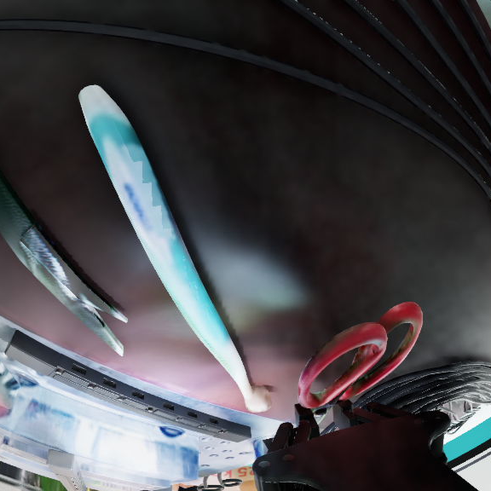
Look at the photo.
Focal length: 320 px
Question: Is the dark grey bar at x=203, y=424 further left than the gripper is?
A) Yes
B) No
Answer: A

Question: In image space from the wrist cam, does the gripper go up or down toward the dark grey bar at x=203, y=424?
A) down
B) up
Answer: A

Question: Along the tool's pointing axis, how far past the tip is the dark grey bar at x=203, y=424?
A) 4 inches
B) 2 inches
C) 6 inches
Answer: B

